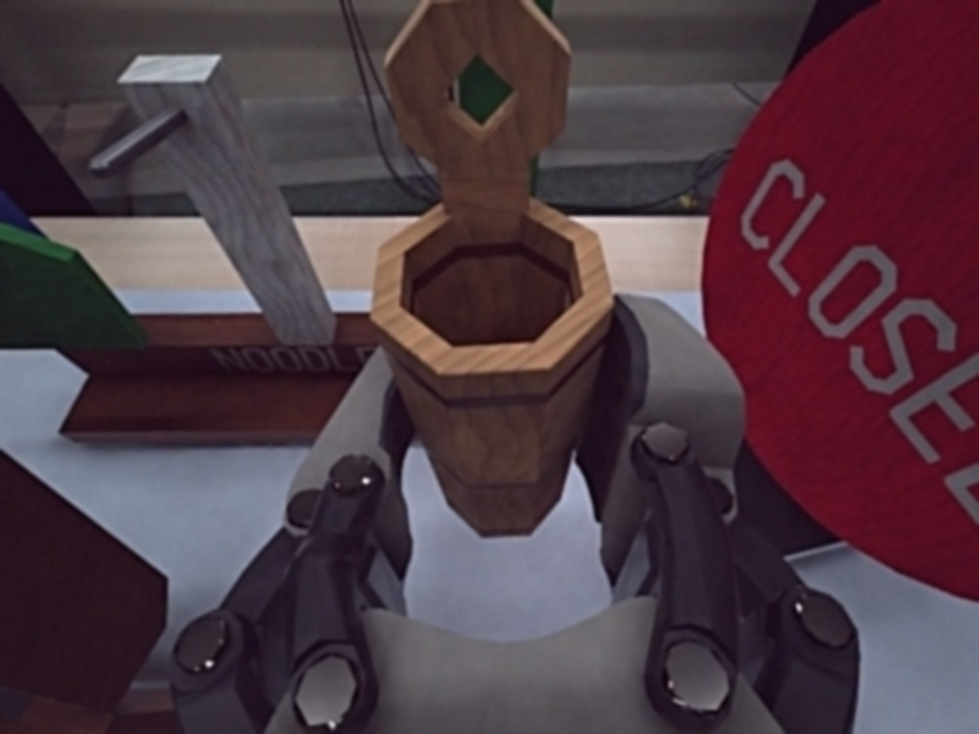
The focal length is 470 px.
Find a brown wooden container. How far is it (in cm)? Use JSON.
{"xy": [448, 298], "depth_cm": 11.0}
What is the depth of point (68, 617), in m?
0.100
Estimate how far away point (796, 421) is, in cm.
18.6
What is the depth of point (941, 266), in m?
0.127
